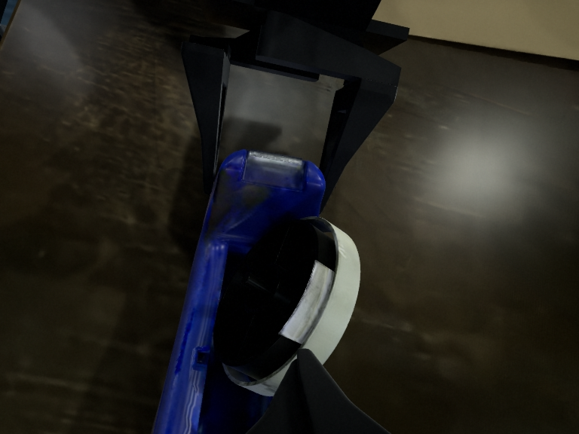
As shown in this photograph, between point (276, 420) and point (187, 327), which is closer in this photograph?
point (276, 420)

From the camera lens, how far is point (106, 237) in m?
0.305

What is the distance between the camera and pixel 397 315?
0.326m

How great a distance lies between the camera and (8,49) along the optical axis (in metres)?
0.322

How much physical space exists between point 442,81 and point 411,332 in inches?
7.71

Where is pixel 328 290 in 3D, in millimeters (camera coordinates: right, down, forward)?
(15, 29, 185)

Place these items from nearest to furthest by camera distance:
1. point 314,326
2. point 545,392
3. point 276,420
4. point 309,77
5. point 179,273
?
1. point 276,420
2. point 314,326
3. point 309,77
4. point 179,273
5. point 545,392

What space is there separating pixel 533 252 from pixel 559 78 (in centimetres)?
15.4

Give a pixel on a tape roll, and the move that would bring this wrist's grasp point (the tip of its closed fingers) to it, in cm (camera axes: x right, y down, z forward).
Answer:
(263,292), offset (-1.4, -0.5, 9.5)

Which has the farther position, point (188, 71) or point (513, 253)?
point (513, 253)

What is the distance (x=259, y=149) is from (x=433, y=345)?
181 millimetres

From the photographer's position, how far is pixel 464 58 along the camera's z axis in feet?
1.260

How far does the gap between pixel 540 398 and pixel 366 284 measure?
145 mm

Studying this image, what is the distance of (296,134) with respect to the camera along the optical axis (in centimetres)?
34.4

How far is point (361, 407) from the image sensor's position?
0.308m

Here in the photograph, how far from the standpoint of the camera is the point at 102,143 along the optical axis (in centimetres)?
31.9

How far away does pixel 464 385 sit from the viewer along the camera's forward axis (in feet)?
1.058

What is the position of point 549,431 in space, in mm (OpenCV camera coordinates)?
(177, 146, 325)
